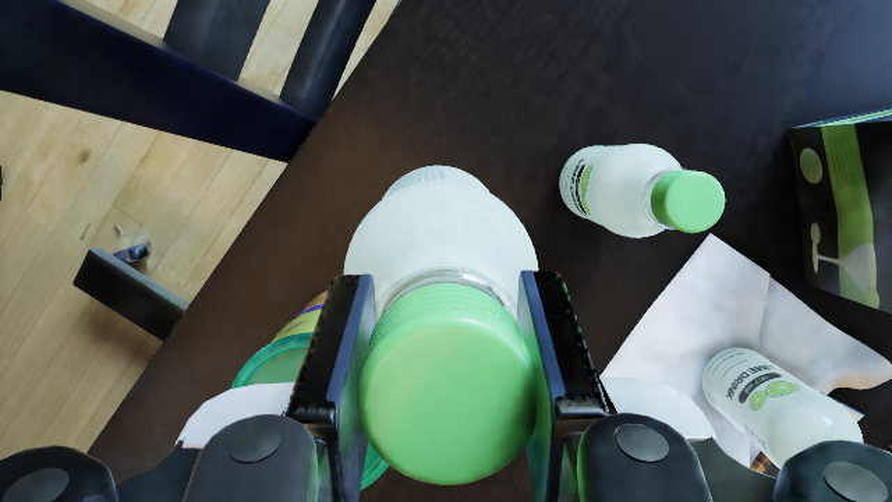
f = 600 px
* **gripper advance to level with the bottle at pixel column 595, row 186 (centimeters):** 20.4
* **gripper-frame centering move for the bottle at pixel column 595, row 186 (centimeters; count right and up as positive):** 7.7, -4.6
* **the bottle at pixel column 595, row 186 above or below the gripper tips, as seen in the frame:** above
